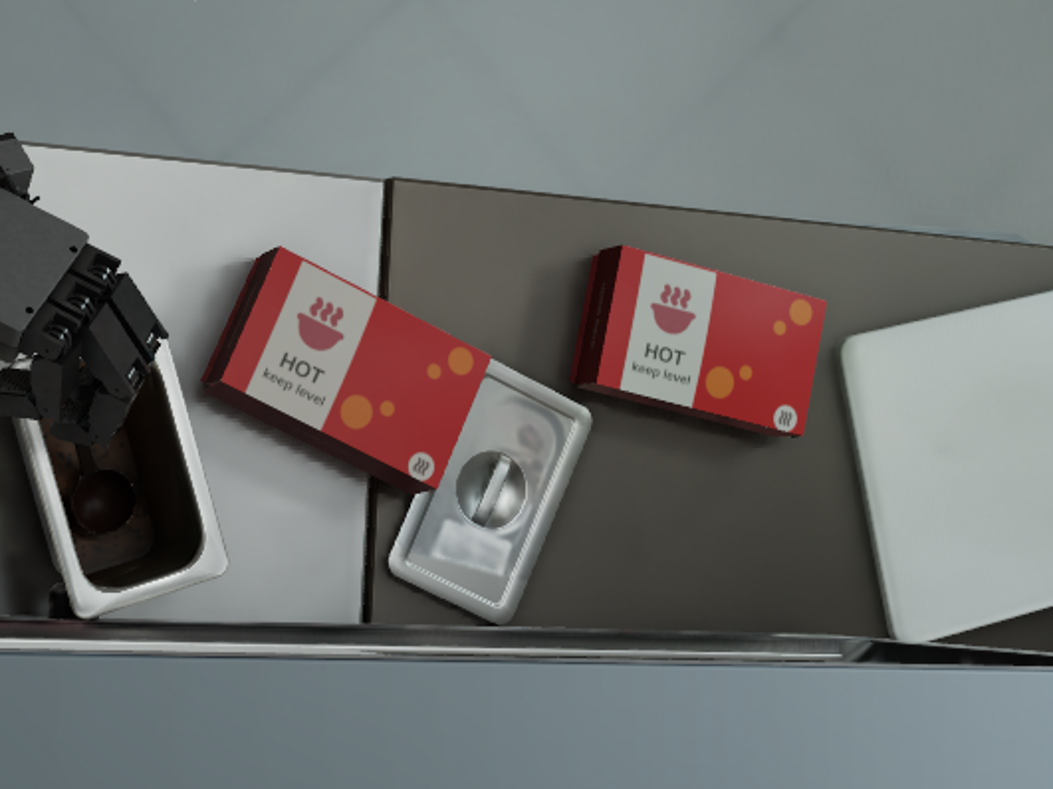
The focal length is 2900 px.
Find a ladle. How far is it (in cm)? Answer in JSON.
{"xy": [102, 514], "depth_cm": 199.6}
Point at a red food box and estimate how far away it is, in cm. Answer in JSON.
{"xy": [387, 361], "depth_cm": 204.9}
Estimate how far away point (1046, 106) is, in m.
3.329
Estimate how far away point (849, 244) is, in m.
2.291
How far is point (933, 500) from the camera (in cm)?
229.6
